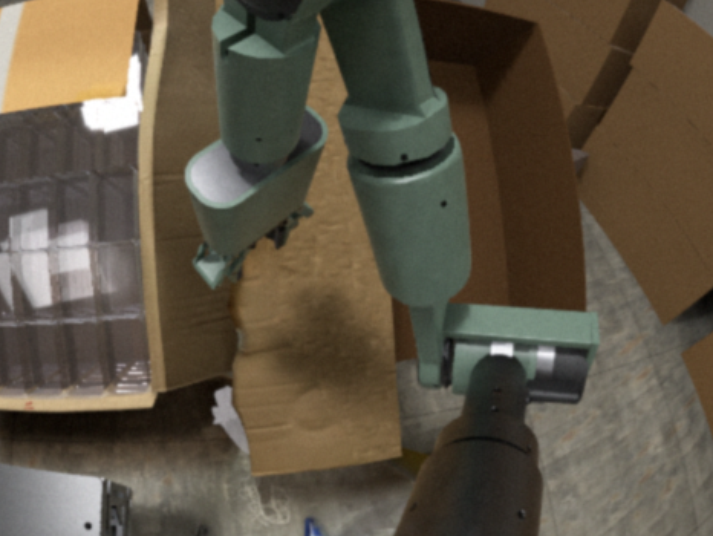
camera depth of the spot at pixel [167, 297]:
57.7 centimetres
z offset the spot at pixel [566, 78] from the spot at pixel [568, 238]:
64.1 centimetres
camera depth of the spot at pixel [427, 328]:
28.2 centimetres
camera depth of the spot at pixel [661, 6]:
92.6 centimetres
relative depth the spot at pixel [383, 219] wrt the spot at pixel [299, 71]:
5.1 centimetres
